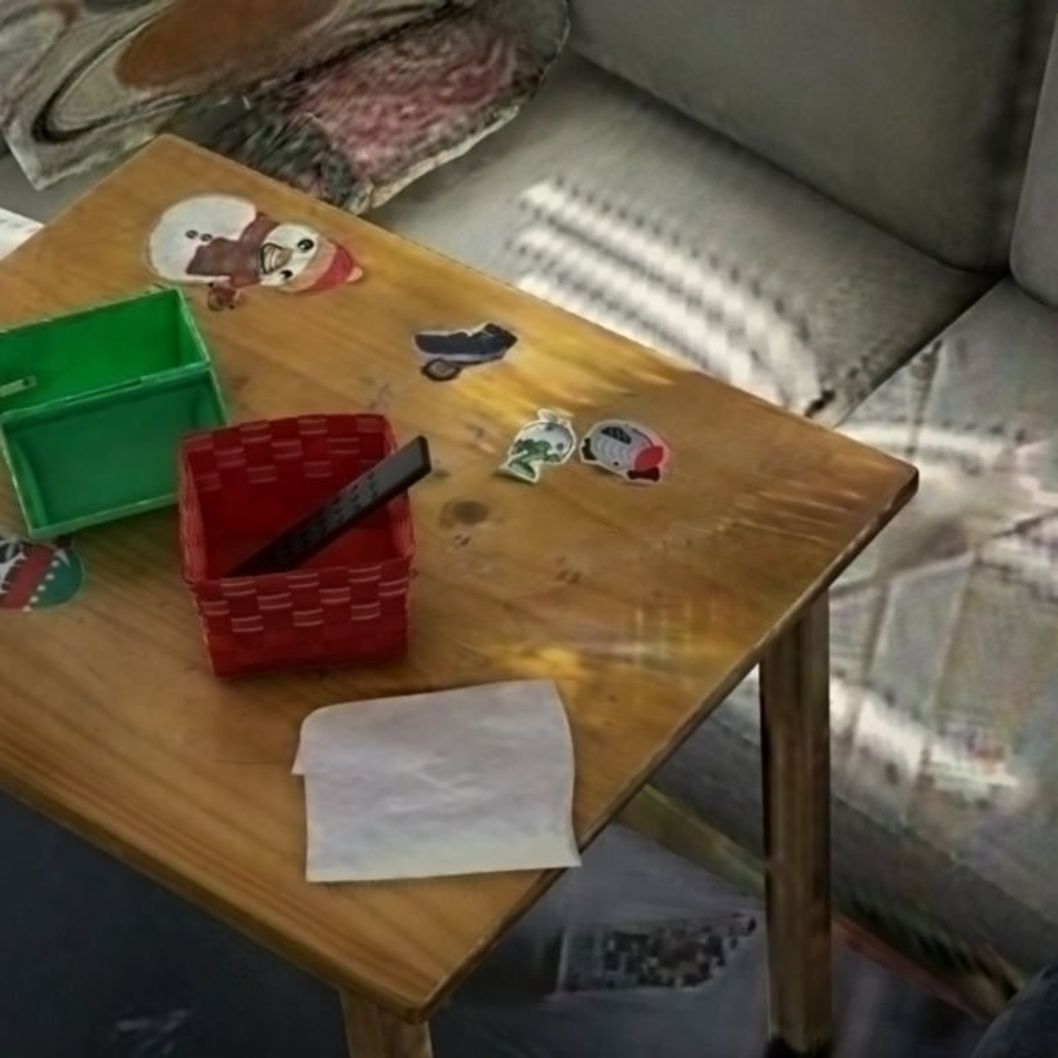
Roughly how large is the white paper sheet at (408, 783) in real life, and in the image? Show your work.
Real span ~ 14.9 cm
Opposite edges: (305, 792), (574, 771)
Span in pixels = sqrt((574 - 305)**2 + (792 - 771)**2) = 270 px
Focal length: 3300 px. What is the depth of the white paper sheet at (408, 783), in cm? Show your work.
Depth = focal length * real span / span in pixels = 3300 * 14.9 / 270 = 182.1 cm
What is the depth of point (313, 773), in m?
1.839
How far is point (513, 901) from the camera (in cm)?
176.8
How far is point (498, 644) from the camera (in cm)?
190.6
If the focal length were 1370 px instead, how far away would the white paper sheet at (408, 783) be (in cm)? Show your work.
Depth = focal length * real span / span in pixels = 1370 * 14.9 / 270 = 75.6 cm
